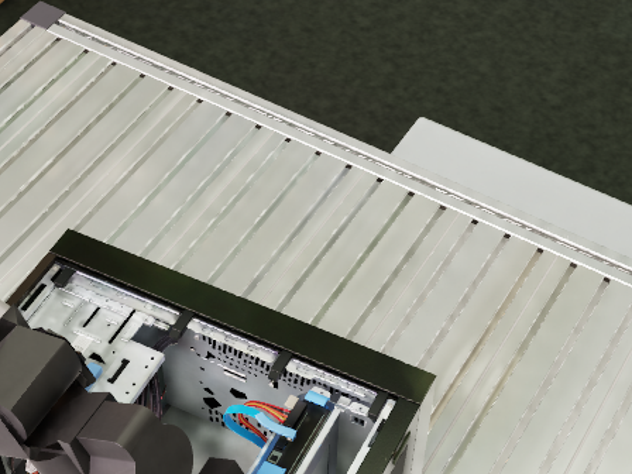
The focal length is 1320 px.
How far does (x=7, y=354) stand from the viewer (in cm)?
92.2

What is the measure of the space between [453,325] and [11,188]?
505 mm

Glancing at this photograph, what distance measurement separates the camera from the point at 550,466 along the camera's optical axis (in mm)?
1249

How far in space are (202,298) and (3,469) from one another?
25.4 centimetres

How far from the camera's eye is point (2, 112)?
155.3 cm

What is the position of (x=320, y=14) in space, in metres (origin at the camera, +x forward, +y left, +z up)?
(2.937, -0.013, 0.482)

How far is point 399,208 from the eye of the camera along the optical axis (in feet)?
4.860

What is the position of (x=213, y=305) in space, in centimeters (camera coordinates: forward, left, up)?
(114.8, 8.8, -5.9)

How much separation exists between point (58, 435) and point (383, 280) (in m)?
0.540

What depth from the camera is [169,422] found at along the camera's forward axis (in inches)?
49.44

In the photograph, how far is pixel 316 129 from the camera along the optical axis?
1548mm

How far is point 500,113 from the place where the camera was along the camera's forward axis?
274.5cm

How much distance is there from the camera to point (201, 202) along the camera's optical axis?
1.467 meters

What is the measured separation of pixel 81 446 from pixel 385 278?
544mm

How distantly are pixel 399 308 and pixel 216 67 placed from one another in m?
1.530

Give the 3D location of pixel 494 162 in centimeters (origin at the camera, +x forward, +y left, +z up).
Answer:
(204.1, -27.6, 11.4)

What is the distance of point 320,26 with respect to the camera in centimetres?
291.2
